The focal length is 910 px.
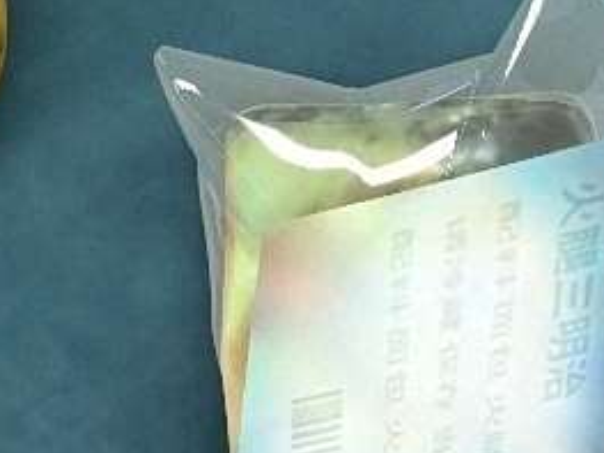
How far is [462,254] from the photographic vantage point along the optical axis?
6.73 inches

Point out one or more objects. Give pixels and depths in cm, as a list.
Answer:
- clear bag [474,309]: 17.3 cm

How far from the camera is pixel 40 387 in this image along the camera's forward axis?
0.243 metres

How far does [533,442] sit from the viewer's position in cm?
17.9

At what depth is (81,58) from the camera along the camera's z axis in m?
0.221

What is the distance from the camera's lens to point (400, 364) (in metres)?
0.177

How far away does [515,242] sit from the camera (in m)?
0.170

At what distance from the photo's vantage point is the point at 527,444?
7.07 inches
